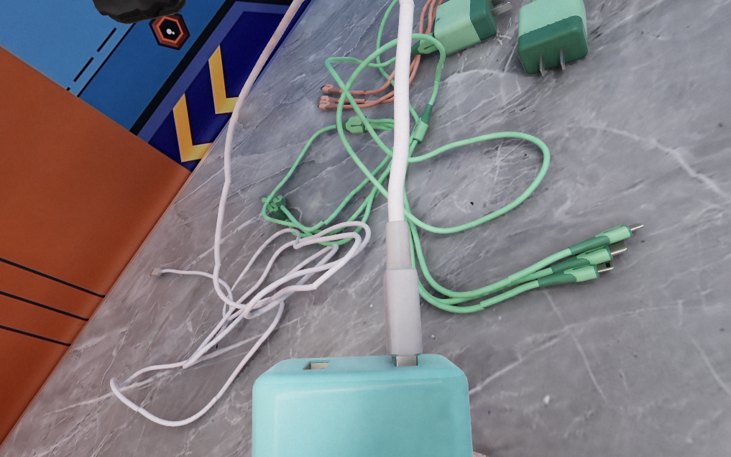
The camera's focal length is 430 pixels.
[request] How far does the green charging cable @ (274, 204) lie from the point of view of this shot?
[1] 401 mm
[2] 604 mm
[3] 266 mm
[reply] 1
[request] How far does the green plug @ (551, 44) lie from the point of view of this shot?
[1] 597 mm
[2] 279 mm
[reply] 2
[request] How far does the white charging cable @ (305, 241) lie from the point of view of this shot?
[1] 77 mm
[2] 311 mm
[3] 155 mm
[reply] 2
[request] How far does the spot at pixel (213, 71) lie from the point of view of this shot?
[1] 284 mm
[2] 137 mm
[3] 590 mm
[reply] 3
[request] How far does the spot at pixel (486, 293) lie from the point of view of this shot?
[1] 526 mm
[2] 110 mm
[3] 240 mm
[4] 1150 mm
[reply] 3
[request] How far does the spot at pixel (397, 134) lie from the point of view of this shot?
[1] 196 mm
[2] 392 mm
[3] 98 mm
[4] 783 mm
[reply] 3
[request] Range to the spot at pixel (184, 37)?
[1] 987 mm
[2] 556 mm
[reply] 2
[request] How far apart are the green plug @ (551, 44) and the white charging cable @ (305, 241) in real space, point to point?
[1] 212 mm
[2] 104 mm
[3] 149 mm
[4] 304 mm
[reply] 1
